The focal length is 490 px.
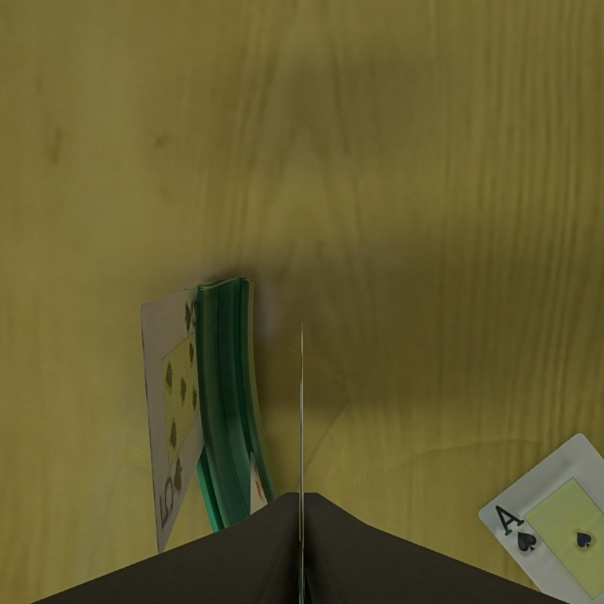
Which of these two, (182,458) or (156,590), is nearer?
(156,590)

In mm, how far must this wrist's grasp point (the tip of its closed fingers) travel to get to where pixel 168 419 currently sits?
57

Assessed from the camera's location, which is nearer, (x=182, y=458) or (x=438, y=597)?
(x=438, y=597)

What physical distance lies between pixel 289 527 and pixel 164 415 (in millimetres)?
81

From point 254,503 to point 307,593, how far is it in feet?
0.347

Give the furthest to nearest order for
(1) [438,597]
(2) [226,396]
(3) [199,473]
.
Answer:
(2) [226,396]
(3) [199,473]
(1) [438,597]

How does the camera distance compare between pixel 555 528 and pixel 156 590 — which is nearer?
pixel 156 590

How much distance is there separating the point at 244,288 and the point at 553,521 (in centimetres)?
18.4

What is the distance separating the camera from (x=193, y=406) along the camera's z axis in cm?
17.8

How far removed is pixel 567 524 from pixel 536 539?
0.054 feet

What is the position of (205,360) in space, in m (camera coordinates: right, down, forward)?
(-0.038, 0.023, 0.193)

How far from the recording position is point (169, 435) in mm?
137

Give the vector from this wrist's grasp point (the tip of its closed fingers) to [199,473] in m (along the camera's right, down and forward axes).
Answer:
(-0.040, 0.024, 0.098)

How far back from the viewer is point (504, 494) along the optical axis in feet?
0.773

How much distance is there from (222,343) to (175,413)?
0.067 m

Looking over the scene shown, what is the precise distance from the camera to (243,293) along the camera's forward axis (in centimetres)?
21.0

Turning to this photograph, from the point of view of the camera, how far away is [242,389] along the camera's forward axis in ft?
0.746

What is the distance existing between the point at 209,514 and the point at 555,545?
167mm

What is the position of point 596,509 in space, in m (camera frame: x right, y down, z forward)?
(0.141, 0.099, 0.236)

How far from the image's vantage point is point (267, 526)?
2.37 inches

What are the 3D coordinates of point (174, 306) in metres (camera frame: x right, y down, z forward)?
(-0.040, 0.001, 0.153)

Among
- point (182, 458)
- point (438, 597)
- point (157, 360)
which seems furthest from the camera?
point (182, 458)

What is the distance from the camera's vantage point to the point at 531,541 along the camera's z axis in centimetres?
23.7

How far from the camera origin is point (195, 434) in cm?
17.9

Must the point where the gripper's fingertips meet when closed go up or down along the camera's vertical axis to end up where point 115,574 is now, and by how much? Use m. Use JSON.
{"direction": "up", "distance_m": 0.021}

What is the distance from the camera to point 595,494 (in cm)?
23.6

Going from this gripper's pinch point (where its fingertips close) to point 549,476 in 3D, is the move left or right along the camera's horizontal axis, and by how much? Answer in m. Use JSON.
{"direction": "right", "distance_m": 0.118}
